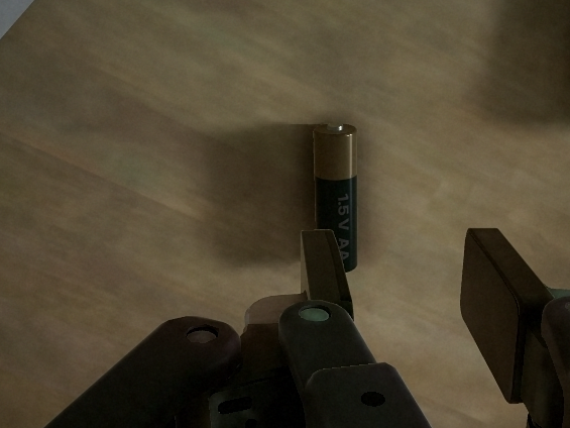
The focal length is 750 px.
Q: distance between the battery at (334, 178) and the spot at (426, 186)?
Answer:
Approx. 3.7 cm
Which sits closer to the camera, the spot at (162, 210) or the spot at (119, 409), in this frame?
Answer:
The spot at (119, 409)
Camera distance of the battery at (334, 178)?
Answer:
Approx. 23.9 cm
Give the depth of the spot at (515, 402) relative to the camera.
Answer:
Approx. 13.7 cm
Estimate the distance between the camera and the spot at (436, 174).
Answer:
Approx. 25.5 cm
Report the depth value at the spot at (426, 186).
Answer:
Approx. 25.7 cm
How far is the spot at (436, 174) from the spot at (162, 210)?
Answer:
Approx. 9.4 cm
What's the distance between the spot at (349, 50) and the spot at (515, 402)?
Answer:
Approx. 13.5 cm
